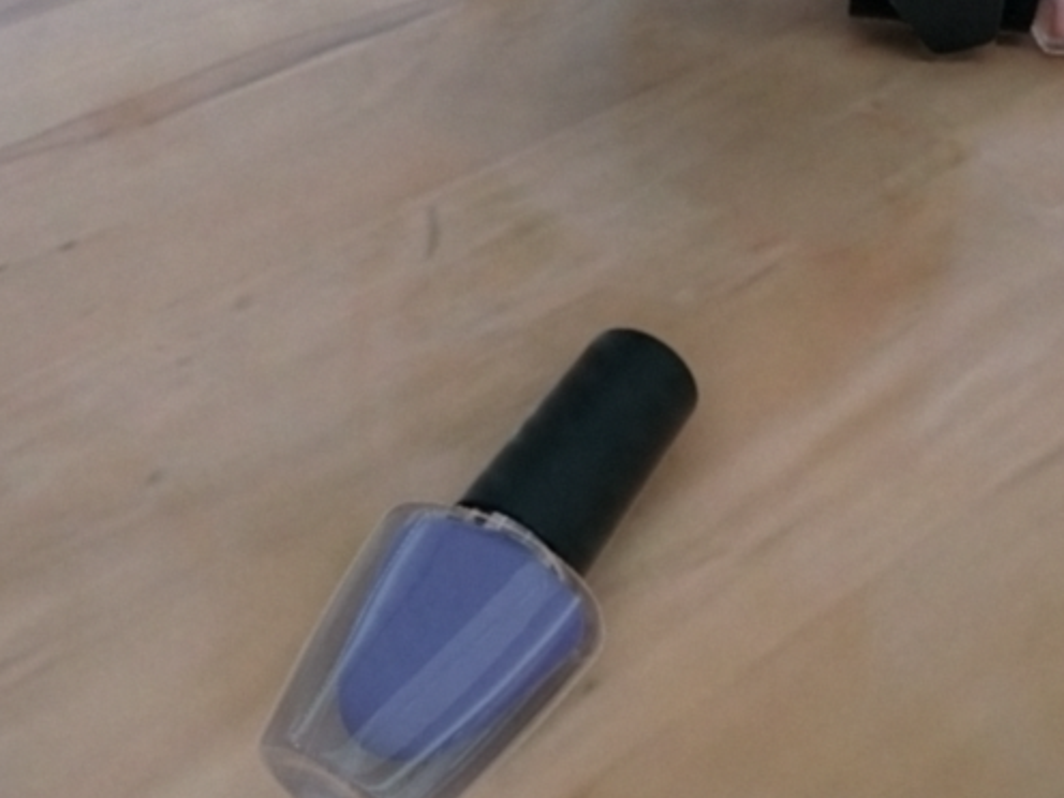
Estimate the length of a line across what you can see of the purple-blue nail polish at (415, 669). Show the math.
Physical size ≈ 2.3 cm
Edge pixels: (330, 596), (512, 752)
Apparent size = √((512 - 330)² + (752 - 596)²) = 240 px
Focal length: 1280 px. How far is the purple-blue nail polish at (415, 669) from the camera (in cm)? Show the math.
Depth = focal length · physical size / apparent size = 1280 · 2.3 / 240 = 12.3 cm
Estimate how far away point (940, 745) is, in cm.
12.8
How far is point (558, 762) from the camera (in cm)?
12.8
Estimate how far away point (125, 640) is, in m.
0.141
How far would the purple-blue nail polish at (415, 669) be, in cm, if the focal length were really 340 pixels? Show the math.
Depth = focal length · physical size / apparent size = 340 · 2.3 / 240 = 3.3 cm
